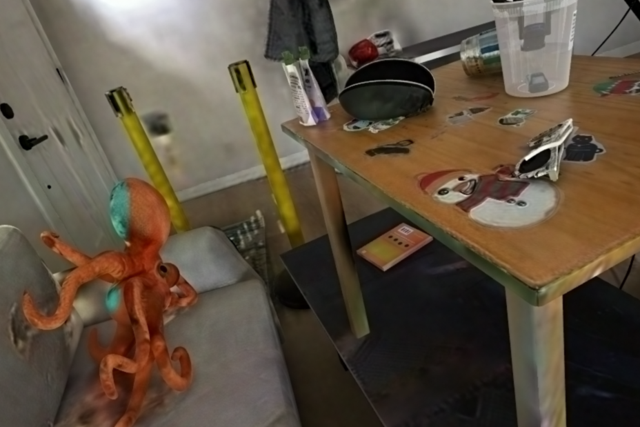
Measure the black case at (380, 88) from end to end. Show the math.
Physical size ≈ 15.8 cm
Endpoints: (340, 91), (435, 86)
Size in pixels = √((435 − 340)² + (91 − 86)²) = 95 px
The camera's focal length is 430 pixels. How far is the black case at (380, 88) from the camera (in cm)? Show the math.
Depth = focal length × physical size ÷ size in pixels = 430 × 15.8 ÷ 95 = 71.5 cm
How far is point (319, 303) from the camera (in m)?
1.148
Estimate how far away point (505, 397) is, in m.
0.796
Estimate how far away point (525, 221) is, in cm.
37.2
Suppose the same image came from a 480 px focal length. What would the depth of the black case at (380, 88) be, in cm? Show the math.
Depth = focal length × physical size ÷ size in pixels = 480 × 15.8 ÷ 95 = 79.8 cm
